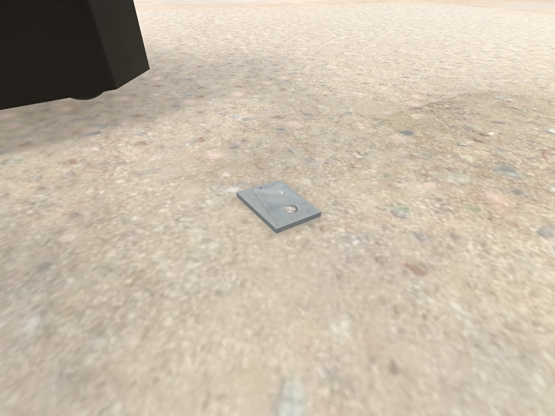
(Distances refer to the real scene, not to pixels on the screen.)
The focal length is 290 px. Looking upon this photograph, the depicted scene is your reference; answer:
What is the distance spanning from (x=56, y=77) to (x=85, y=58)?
0.033 m

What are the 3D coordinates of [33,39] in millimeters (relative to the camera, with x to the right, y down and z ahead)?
(-218, -151, 258)

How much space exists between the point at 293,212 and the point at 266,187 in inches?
1.55

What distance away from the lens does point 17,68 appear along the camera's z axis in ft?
0.853

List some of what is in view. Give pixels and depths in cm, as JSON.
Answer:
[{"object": "grey plate", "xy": [267, 202], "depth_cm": 23.2}]

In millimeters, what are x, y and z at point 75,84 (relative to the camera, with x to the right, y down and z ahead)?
(-206, -126, 293)

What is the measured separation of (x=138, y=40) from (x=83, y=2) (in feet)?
0.294

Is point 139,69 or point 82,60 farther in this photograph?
point 139,69

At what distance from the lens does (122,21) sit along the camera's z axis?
1.054ft

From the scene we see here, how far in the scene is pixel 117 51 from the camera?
316mm

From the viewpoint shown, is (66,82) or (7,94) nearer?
(7,94)

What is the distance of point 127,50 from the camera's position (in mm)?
334

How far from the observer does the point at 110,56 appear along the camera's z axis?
0.305 m

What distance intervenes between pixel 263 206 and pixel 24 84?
0.256 meters

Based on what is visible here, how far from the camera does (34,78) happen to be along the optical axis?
0.889 ft

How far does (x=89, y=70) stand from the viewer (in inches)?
11.59

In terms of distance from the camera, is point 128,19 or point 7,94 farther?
point 128,19

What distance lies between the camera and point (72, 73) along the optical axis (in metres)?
0.287
